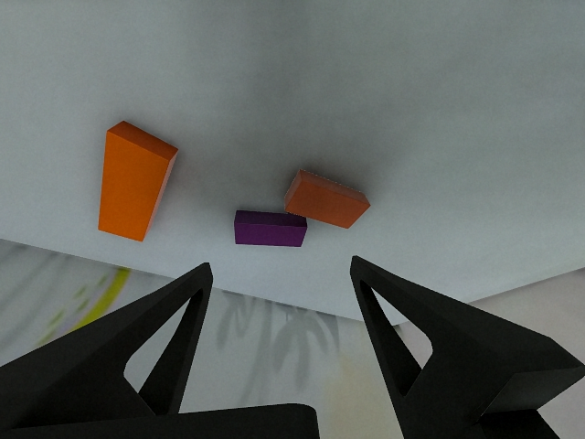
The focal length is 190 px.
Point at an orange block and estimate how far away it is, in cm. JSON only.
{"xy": [137, 188], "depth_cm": 11.4}
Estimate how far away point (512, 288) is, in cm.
32.9
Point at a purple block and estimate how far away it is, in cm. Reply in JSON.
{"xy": [248, 221], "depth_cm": 14.5}
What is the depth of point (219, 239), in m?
0.177
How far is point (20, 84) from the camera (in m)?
0.087
